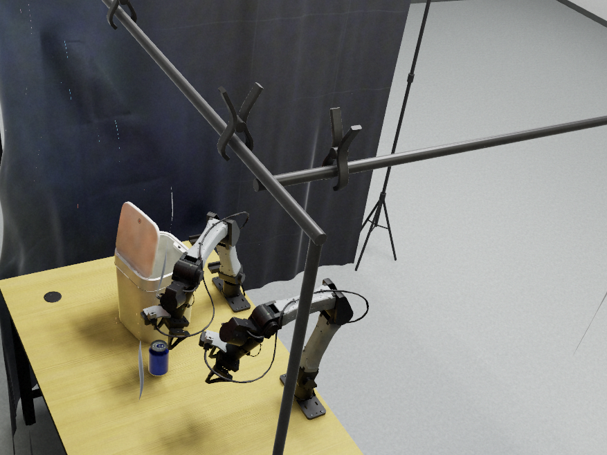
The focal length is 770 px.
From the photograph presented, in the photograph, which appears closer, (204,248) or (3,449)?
(204,248)

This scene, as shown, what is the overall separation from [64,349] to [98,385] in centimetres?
19.9

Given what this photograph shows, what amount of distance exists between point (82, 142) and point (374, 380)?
1694 millimetres

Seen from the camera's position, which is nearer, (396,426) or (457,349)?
(396,426)

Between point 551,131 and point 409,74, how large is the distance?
2413 mm

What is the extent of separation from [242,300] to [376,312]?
1346 millimetres

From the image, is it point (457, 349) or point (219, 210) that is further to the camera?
point (457, 349)

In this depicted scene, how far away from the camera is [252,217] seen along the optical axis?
373.6 centimetres

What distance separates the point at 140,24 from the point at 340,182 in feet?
6.46

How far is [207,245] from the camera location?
2396mm

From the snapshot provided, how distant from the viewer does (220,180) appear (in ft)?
11.58

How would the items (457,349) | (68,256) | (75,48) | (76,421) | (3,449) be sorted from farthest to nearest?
(457,349)
(68,256)
(3,449)
(75,48)
(76,421)

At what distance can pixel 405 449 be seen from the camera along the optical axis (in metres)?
3.31

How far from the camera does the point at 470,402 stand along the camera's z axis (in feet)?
11.76

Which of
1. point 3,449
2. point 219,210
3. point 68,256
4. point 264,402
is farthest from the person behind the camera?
point 219,210

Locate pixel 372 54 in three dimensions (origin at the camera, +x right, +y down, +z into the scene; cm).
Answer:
(31.4, -79.1, 357.2)

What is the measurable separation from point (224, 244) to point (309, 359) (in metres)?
0.50

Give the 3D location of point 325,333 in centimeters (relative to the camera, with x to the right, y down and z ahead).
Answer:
(6.7, 32.1, 232.0)

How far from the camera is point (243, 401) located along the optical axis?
245.0cm

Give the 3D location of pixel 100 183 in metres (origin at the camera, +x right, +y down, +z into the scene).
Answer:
(-0.836, -0.179, 3.225)

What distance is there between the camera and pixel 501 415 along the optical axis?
3547mm

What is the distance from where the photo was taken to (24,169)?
9.566ft

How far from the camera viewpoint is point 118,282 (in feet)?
8.43
